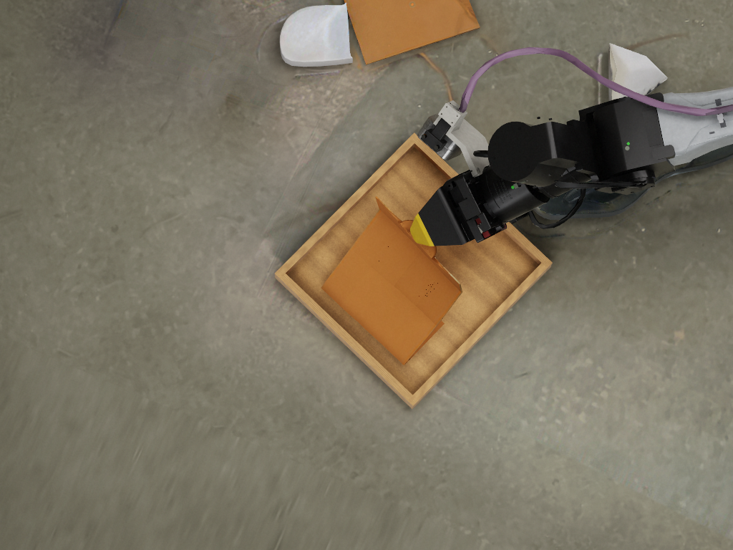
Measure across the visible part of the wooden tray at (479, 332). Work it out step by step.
Real size ≈ 20.2 cm
Edge pixels: (410, 403), (544, 266)
Apparent size = sqrt((544 - 410)^2 + (403 - 266)^2) = 192 px
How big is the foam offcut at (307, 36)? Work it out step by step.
Real size ≈ 7.3 cm
Edge pixels: (279, 39), (348, 33)
Apparent size = sqrt((348 - 279)^2 + (39 - 33)^2) = 69 px
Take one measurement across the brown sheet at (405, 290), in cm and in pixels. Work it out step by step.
Real size ≈ 13.0 cm
Edge pixels: (354, 242), (442, 325)
Apparent size = sqrt((442 - 354)^2 + (325 - 242)^2) = 121 px
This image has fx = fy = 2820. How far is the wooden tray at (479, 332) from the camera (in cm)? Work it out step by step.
Distance = focal length * real size / apparent size = 2820 * 20.2 / 192 = 296.7 cm
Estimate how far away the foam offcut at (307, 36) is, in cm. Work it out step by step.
Distance = focal length * real size / apparent size = 2820 * 7.3 / 69 = 298.3 cm
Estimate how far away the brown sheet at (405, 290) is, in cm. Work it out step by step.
Distance = focal length * real size / apparent size = 2820 * 13.0 / 121 = 303.0 cm
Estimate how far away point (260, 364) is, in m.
2.945
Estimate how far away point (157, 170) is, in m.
2.982
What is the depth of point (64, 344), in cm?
294.6
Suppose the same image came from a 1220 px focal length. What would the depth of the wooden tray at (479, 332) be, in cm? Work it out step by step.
Distance = focal length * real size / apparent size = 1220 * 20.2 / 192 = 128.4 cm
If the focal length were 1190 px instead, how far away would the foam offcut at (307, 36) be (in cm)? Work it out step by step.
Distance = focal length * real size / apparent size = 1190 * 7.3 / 69 = 125.9 cm
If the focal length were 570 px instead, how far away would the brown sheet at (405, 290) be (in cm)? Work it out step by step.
Distance = focal length * real size / apparent size = 570 * 13.0 / 121 = 61.2 cm
